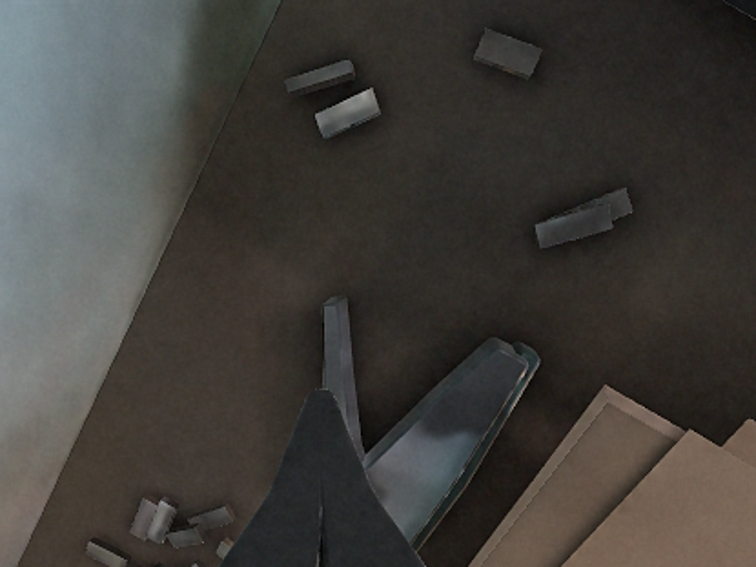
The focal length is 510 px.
1. Want to know: the blue-grey tapered bar seen at [418, 476] or the point at [472, 484], nearer the gripper tips?
the blue-grey tapered bar seen at [418, 476]
2. Tell me which way, left or right, the TCP should go for the small grey block seen at [512, 53].
right
3. After a 32 cm push forward along its pointing axis, is the end effector still shy of the point at [536, 110]? (yes/no)
no
4. how far till the fingertips are even with the small grey block seen at [512, 53]
about 13.6 cm
5. For the next grasp on the point at [536, 110], shift left or shift right?
right
